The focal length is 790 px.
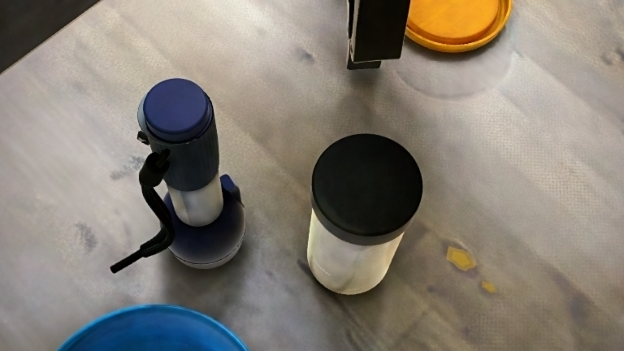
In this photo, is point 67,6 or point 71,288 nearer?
point 71,288

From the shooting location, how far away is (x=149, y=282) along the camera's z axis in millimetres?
441

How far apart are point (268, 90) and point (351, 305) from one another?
145mm

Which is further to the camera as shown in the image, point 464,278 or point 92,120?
point 92,120

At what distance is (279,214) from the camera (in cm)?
45.9

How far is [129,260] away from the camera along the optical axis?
415mm

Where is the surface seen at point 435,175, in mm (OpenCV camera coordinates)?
(73, 0, 472)

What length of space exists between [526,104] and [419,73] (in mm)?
69

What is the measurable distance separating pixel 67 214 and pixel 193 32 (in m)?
0.14

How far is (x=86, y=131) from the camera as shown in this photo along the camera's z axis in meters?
0.48

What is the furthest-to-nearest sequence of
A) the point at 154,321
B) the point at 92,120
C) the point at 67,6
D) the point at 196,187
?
the point at 67,6 → the point at 92,120 → the point at 154,321 → the point at 196,187

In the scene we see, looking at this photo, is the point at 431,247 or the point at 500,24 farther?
the point at 500,24

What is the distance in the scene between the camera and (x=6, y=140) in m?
0.47

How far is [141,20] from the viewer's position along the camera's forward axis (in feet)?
1.68

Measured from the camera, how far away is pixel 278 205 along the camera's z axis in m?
0.46

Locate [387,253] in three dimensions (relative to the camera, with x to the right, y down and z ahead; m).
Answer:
(0.037, 0.037, 0.383)

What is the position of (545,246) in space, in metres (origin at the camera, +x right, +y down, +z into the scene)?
(0.134, 0.041, 0.456)

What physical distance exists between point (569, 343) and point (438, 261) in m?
0.08

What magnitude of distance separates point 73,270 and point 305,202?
136 mm

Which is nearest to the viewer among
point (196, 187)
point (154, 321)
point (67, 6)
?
point (196, 187)

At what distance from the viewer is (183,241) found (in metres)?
0.41

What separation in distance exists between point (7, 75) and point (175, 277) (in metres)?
0.17

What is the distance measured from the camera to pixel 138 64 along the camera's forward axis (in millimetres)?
498
